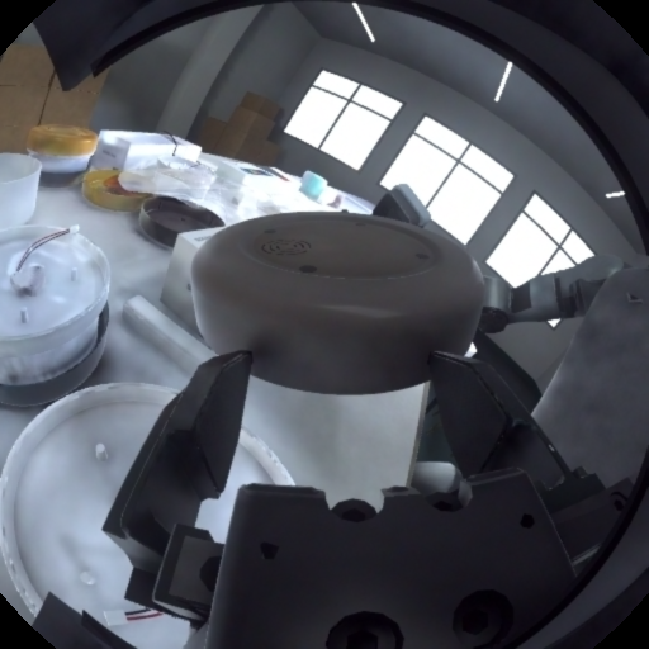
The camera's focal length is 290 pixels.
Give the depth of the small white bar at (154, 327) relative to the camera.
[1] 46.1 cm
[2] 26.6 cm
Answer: [2] 26.6 cm
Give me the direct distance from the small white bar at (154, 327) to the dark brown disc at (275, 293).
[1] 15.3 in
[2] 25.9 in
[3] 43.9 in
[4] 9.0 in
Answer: [4] 9.0 in
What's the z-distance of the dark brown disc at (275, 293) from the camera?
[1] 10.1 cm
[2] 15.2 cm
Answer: [1] 10.1 cm
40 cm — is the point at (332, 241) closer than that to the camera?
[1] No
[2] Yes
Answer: [2] Yes
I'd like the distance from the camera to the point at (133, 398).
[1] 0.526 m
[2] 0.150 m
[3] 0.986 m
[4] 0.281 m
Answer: [2] 0.150 m
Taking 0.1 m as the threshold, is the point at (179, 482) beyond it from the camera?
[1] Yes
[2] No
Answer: [2] No
